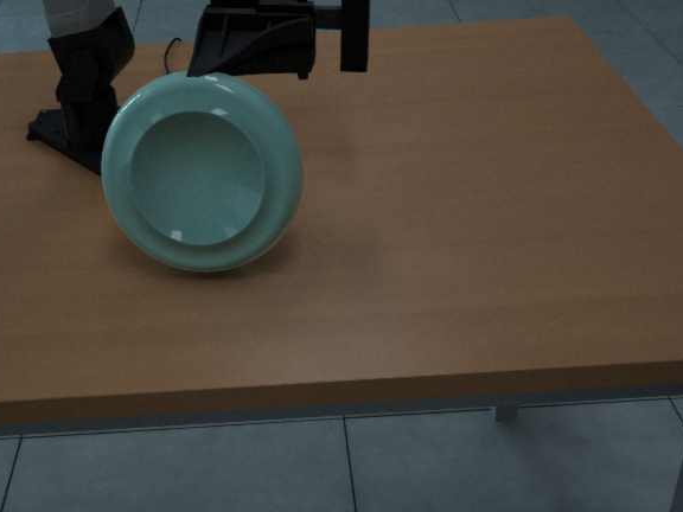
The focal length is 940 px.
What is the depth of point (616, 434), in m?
1.656
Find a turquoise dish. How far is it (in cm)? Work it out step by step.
Pixel: (172, 194)
Edges: (100, 171), (303, 171)
Apparent span = 303 - 100 = 203 px
Real span ≈ 17.8 cm
Distance from the camera = focal length · real span / apparent span = 940 · 17.8 / 203 = 82.4 cm
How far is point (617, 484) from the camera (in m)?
1.562
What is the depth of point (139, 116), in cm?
80.4
